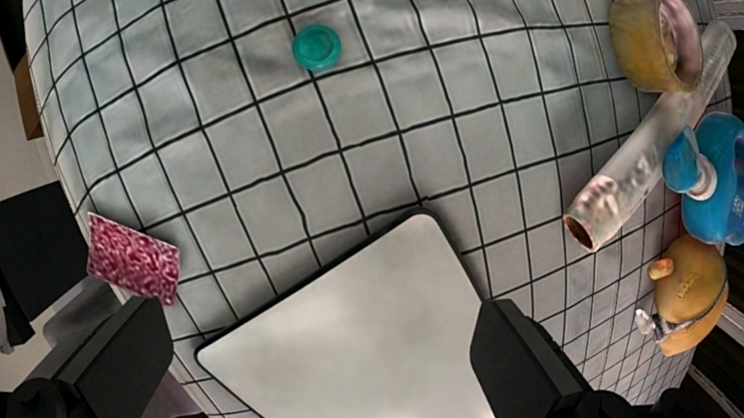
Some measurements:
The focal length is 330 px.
(1) how far left right up down to get on the whiteboard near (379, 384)
A rough figure will do.
Solution: right by 4 cm / down by 16 cm
(2) how much sideways and how much vertical for the gripper to target the yellow plush toy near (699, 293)
A rough figure will do.
Solution: right by 35 cm / down by 6 cm
(3) Looking at this frame, how far are the fingertips from the teal round disc? A rough figure will do.
Solution: ~15 cm
(4) How far is the yellow tape roll near (636, 39) from the tool's pointing line, up or down, in the wrist camera image? A rough figure will do.
Solution: up by 14 cm
(5) The surface at (661, 299): how far above or below the gripper axis, as the wrist camera sees it? A rough figure will do.
Solution: down by 9 cm
(6) Sideways move to line up with the yellow tape roll near (636, 39), please. A rough figure will do.
Solution: right by 23 cm
(7) what's the side-to-side gap from the fingers to the playing card
A rough figure will do.
Solution: left by 14 cm
(8) What lateral offset do the fingertips have to make up to be aligned with the surface at (661, 299)? A rough figure will do.
Solution: right by 34 cm
